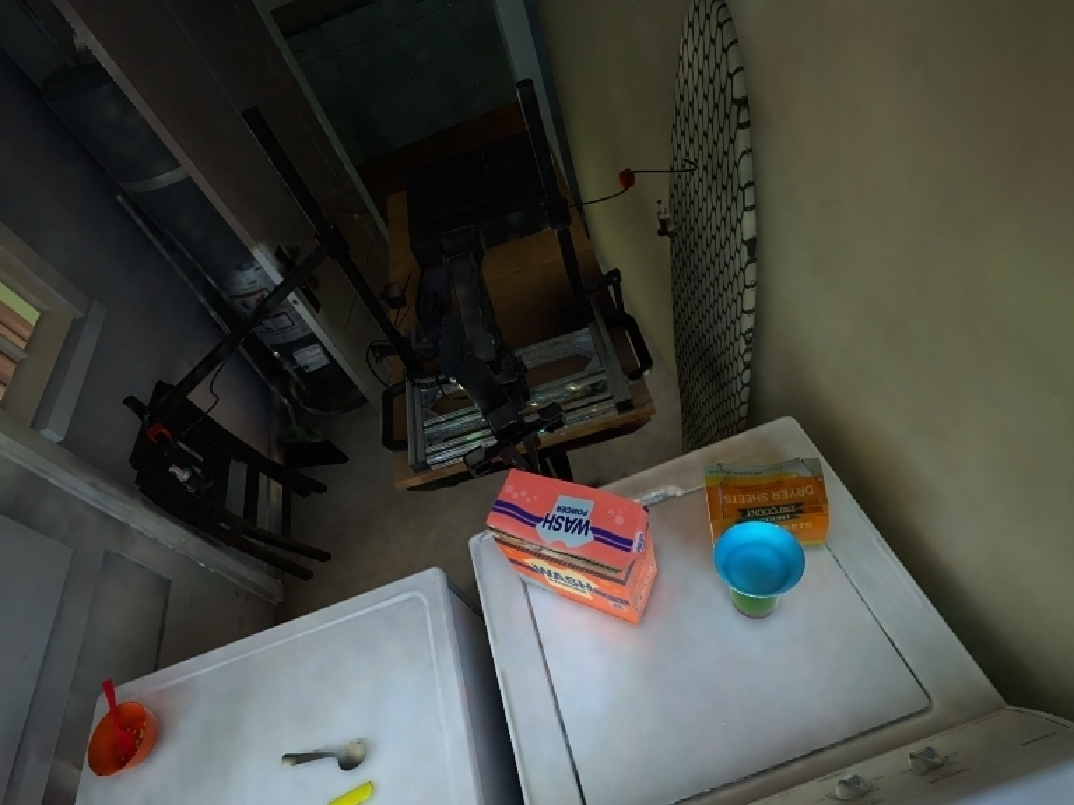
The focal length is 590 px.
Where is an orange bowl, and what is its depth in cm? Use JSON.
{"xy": [106, 737], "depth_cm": 108.3}
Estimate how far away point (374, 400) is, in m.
2.39
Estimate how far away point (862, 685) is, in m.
0.85
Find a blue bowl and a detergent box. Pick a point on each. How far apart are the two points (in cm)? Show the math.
Blue bowl: at (751, 573), depth ~ 88.2 cm
Detergent box: at (530, 519), depth ~ 90.0 cm
Gap across the image ~ 34.1 cm
Depth gap = 90.0 - 88.2 = 1.8 cm
Total distance = sqrt(gap across the image**2 + depth gap**2) = sqrt(34.1**2 + 1.8**2) = 34.1 cm
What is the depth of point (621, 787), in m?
0.85
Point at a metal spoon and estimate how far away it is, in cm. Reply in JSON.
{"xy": [350, 752], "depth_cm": 97.8}
